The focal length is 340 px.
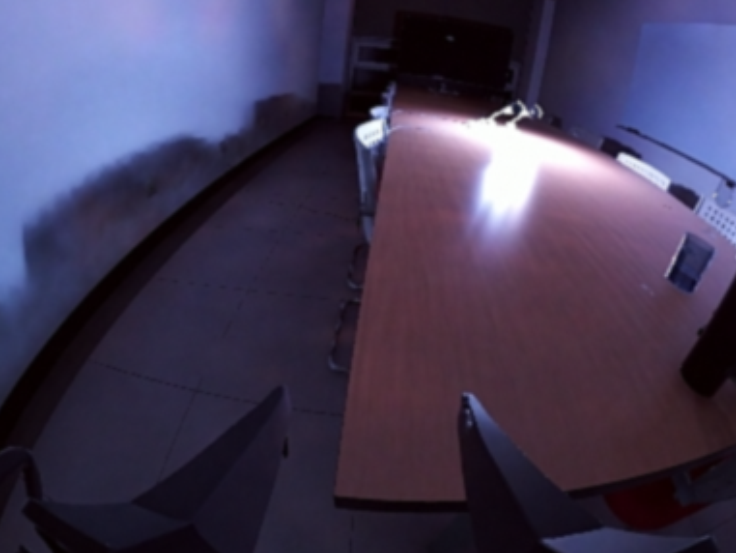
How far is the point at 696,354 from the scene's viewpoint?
0.854ft

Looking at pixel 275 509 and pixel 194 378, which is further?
pixel 194 378

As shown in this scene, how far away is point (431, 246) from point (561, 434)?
12.59 inches

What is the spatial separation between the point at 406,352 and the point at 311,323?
1146mm

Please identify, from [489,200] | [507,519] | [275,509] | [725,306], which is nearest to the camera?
[507,519]

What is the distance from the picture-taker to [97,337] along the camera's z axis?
1.220 meters

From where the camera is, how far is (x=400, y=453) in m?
0.234

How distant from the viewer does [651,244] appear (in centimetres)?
60.9

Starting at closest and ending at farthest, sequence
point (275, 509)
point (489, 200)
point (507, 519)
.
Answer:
1. point (507, 519)
2. point (489, 200)
3. point (275, 509)

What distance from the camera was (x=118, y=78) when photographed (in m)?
1.207

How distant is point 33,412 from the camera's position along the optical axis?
0.839 m

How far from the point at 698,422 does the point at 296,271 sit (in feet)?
5.519

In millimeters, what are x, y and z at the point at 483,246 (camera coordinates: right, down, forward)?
(178, -47, 510)

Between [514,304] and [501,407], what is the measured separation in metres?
0.160

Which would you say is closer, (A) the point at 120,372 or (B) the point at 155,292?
(A) the point at 120,372

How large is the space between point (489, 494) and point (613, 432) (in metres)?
0.274

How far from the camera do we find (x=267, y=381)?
1161 millimetres

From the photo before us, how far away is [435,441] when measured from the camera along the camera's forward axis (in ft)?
0.797

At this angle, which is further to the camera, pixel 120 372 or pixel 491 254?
pixel 120 372

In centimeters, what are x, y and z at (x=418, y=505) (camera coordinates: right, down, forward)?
(3.2, 16.2, 20.5)

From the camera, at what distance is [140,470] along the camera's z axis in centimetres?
80.0

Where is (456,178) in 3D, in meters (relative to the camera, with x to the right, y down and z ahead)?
(0.211, -0.236, 0.787)

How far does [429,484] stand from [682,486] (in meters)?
0.461
